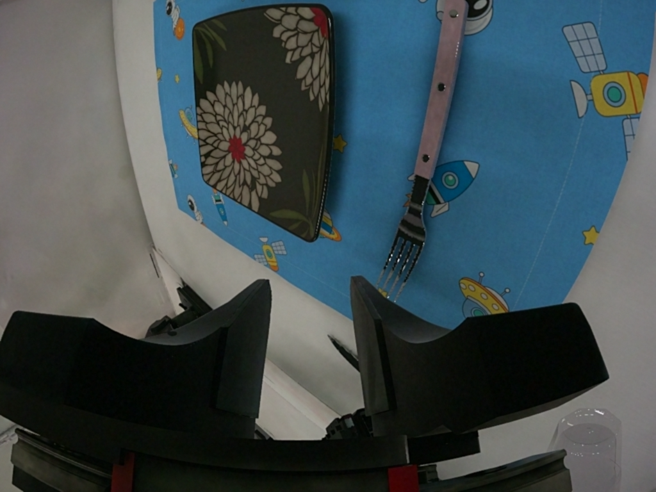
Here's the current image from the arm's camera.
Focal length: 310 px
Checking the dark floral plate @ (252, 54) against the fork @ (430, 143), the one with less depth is the fork.
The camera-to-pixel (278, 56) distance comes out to 22.3 cm.
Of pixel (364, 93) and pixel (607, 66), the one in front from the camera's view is pixel (607, 66).
